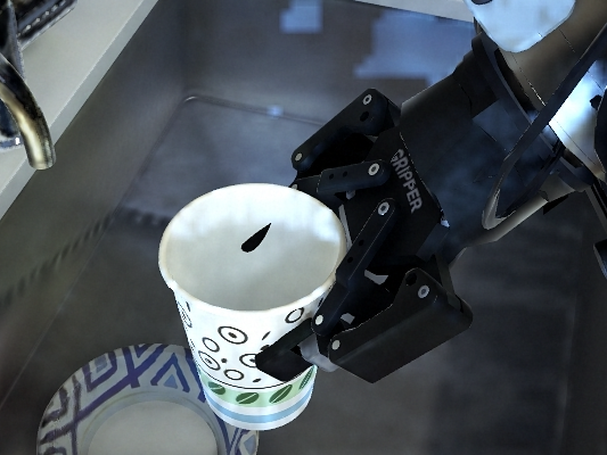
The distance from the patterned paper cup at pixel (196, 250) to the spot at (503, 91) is 18.1 centimetres.
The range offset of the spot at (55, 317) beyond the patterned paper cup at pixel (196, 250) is 28.9 centimetres.
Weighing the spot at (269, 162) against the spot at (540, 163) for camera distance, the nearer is the spot at (540, 163).
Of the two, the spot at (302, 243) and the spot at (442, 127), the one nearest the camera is the spot at (442, 127).
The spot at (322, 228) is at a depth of 47.8 centimetres.
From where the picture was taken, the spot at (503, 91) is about 38.5 centimetres away.
